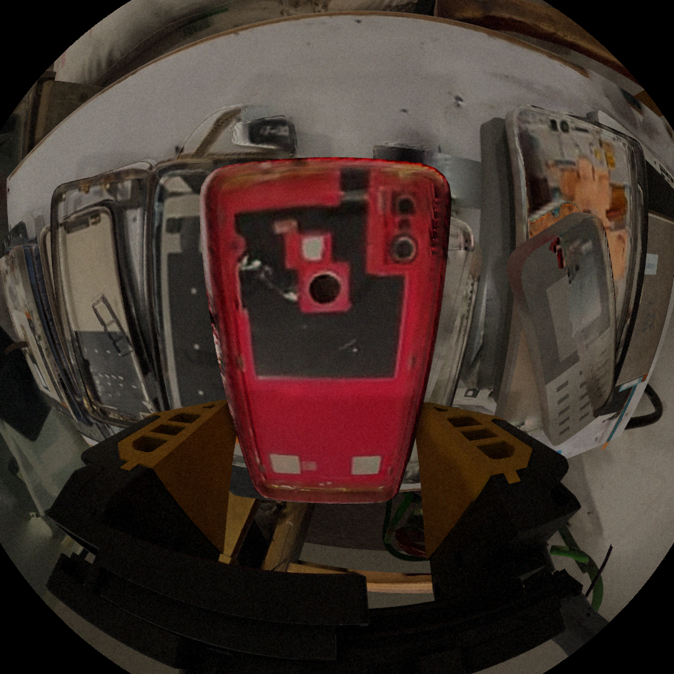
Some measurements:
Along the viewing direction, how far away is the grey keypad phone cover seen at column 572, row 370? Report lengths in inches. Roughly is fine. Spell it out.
three inches

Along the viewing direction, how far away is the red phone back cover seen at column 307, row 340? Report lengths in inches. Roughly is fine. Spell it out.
four inches

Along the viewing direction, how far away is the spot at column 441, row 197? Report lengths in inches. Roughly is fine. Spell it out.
three inches

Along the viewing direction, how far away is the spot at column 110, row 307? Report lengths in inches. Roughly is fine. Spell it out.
five inches

